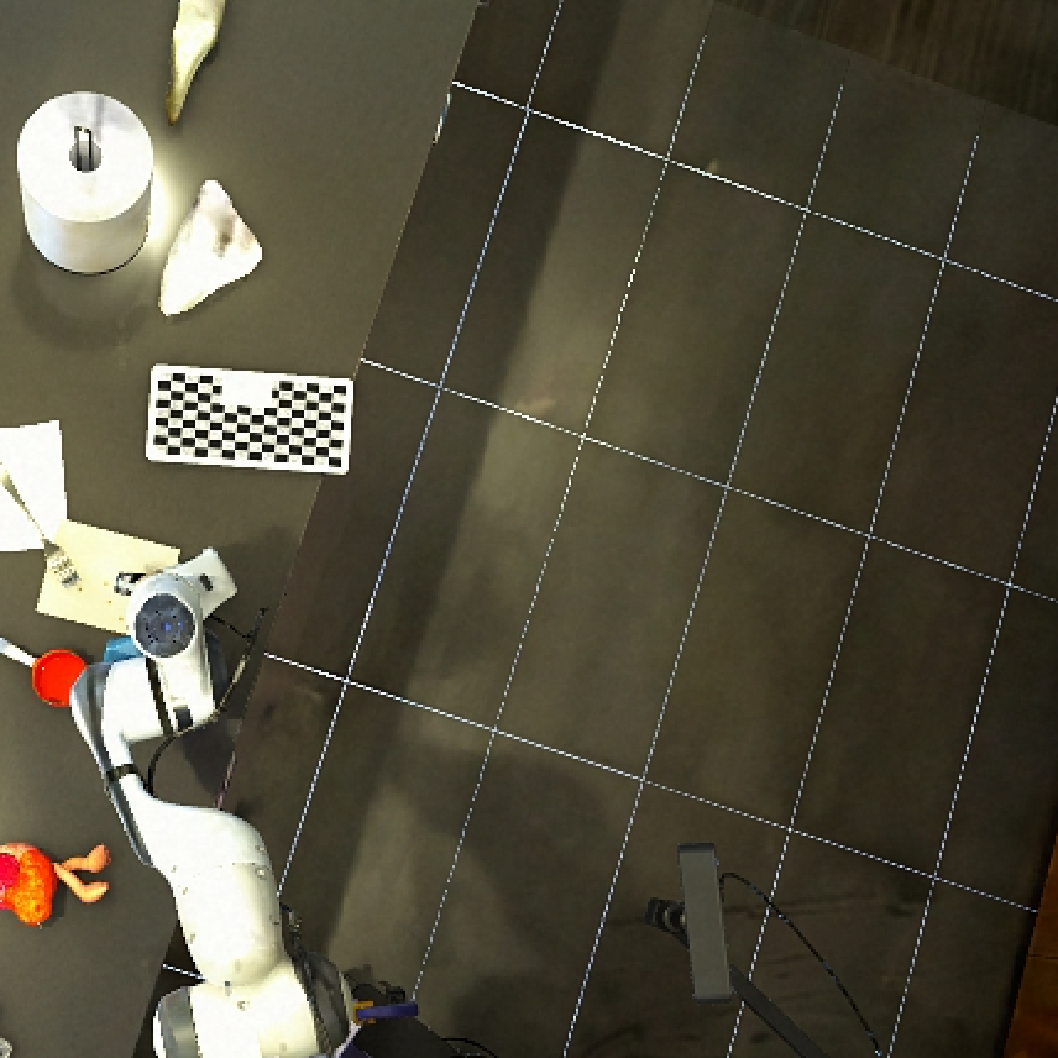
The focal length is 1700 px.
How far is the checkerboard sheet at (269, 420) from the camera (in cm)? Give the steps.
Physical size ~ 27.5 cm
Endpoints: (148, 412), (350, 426)
Size in the image = sqrt((350 - 148)**2 + (426 - 412)**2) = 202 px
Distance from the camera = focal length * physical size / size in the image = 1700 * 27.5 / 202 = 231.4 cm
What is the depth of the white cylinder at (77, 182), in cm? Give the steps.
Physical size ~ 16.4 cm
Endpoints: (20, 182), (153, 182)
Size in the image = 153 - 20 = 133 px
Distance from the camera = focal length * physical size / size in the image = 1700 * 16.4 / 133 = 209.6 cm
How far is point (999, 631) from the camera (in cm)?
339.0
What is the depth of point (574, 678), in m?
3.275
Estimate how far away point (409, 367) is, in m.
3.316
